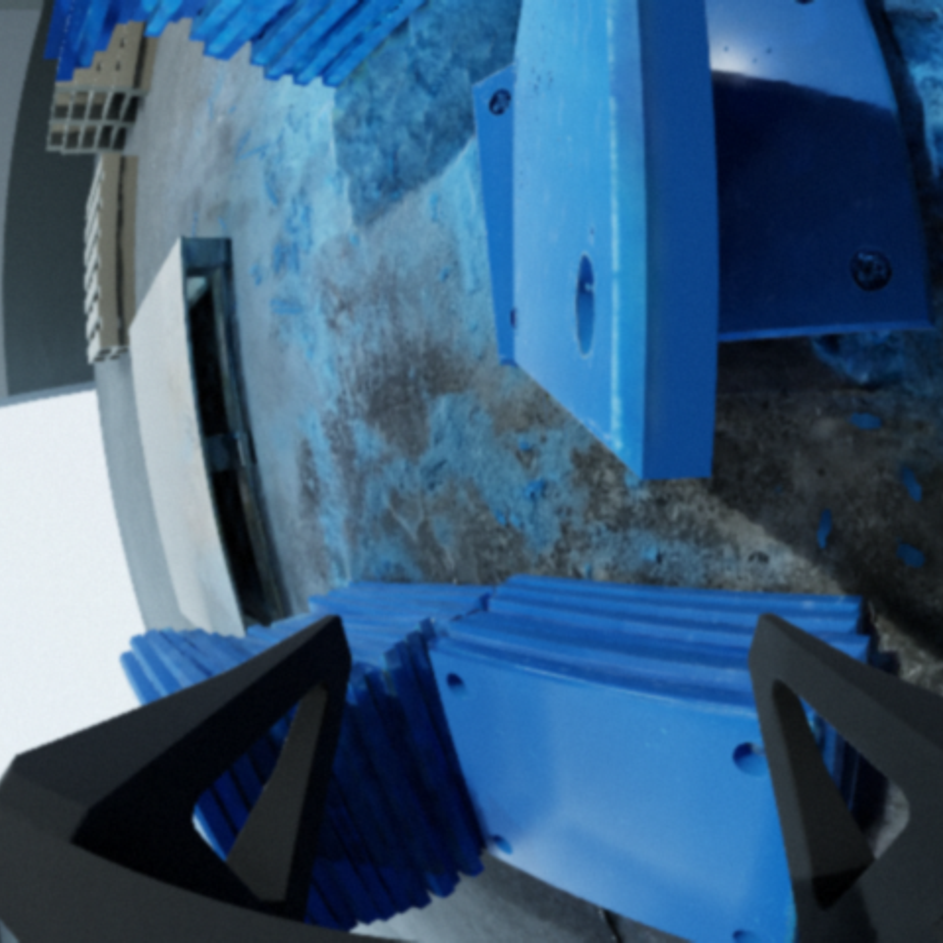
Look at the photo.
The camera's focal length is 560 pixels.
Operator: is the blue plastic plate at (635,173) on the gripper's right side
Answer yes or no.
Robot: yes
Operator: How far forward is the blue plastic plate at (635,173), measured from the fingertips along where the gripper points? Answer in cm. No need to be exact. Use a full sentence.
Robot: Counting only the direction the gripper points, the blue plastic plate at (635,173) is ahead of the jaw tips by 8 centimeters.
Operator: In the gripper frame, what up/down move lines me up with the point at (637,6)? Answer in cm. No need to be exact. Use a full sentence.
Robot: The TCP, moving up or down in gripper coordinates to center on the point at (637,6), needs to go 15 centimeters up.
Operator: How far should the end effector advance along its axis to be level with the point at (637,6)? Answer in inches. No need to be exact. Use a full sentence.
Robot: Depth-wise, along the approach, the point at (637,6) lies in front of the fingers by 3 inches.
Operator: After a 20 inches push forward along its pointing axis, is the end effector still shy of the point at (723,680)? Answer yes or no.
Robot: no
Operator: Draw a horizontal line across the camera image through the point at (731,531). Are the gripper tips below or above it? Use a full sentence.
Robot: In the camera image, the gripper tips are below the point at (731,531).
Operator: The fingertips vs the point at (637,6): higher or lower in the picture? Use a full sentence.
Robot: The fingertips are lower in the picture.
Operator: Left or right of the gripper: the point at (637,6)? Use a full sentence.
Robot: Relative to my fingers, the point at (637,6) is on my right.
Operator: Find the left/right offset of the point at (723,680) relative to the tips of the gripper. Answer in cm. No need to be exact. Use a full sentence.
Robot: The lateral move that lines the hand up with the point at (723,680) is 16 centimeters to the right.
